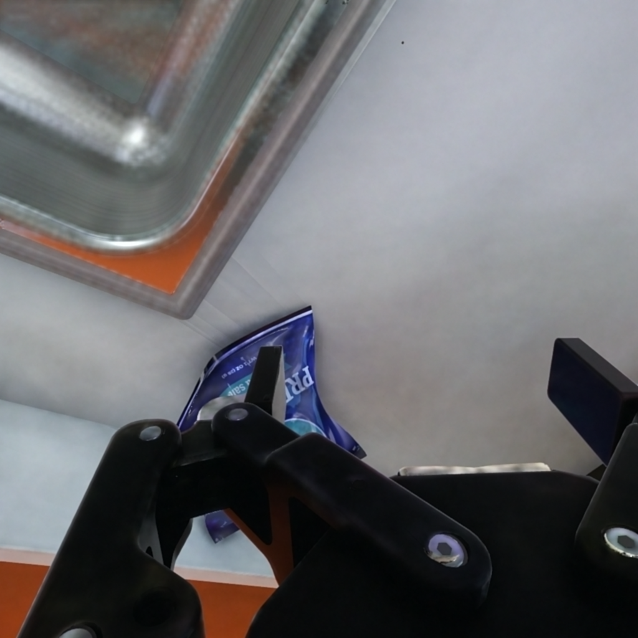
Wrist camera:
Which object, point [389, 503] or point [22, 228], has more distance to the camera?
A: point [389, 503]
B: point [22, 228]
B
how far away is point [502, 317] from the camera in this shot
A: 785 millimeters
B: 392 millimeters
B
How far off is point [424, 85] from whoever took this picture?
A: 72 millimeters
B: 172 millimeters
C: 111 millimeters
D: 267 millimeters
D
If I drew a straight line from point [502, 317] to point [389, 503], how long would it be?
A: 345 millimeters
B: 671 millimeters
A
Work out how far point [22, 228] is from point [424, 85].
A: 504 millimeters
B: 236 millimeters
B
Depth to point [190, 445], please.
A: 109 millimeters
B: 252 millimeters
C: 382 millimeters
D: 166 millimeters
A
Is it point [374, 536] or point [31, 129] that's farther from the camera?
A: point [31, 129]
B: point [374, 536]
A
Point [190, 445] to point [31, 129], how far?
A: 306 millimeters
B: 553 millimeters
C: 1000 millimeters
D: 169 millimeters
A
